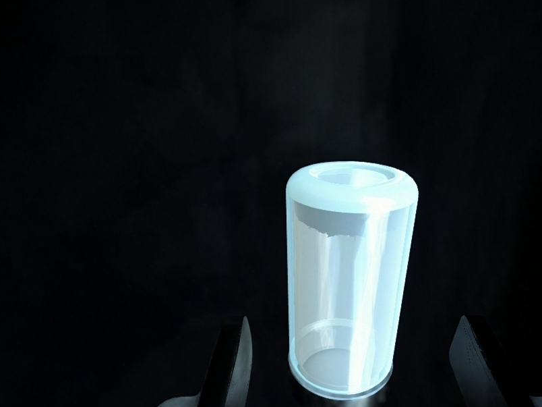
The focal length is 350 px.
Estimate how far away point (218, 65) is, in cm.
11.6
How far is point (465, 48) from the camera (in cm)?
11.5
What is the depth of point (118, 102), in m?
0.12
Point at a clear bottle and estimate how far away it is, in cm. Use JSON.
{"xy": [350, 293], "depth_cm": 10.7}
